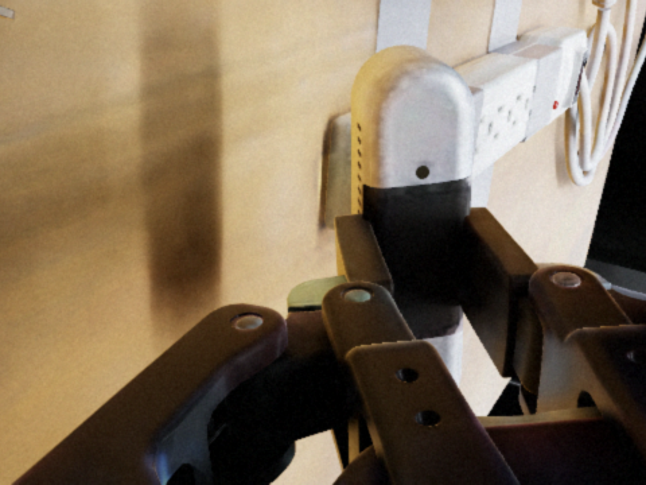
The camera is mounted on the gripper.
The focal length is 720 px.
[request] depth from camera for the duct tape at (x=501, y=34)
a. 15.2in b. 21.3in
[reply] a
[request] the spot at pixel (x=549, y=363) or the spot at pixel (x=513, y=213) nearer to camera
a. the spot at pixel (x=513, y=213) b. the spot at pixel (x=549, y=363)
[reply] b
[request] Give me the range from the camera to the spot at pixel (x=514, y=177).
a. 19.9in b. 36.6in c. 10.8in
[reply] a
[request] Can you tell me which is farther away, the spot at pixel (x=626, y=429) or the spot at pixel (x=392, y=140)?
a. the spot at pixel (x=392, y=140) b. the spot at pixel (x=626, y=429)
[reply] a
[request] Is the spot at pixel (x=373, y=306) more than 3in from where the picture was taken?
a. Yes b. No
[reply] a
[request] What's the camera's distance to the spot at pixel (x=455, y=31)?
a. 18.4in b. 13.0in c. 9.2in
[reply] b
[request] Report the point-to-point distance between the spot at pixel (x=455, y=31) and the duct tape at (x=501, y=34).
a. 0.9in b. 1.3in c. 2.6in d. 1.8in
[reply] c
